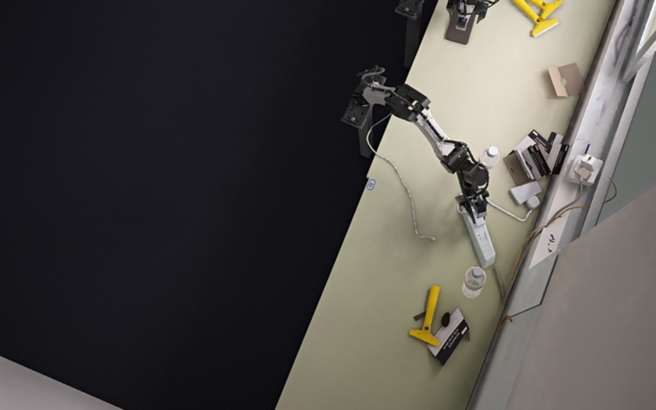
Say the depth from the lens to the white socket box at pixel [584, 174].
261 centimeters
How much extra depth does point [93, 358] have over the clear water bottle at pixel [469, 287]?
91 centimeters
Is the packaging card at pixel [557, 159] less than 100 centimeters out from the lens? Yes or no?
No
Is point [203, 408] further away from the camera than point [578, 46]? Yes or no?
Yes
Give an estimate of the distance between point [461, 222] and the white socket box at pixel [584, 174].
45 centimeters
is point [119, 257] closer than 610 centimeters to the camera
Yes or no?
Yes
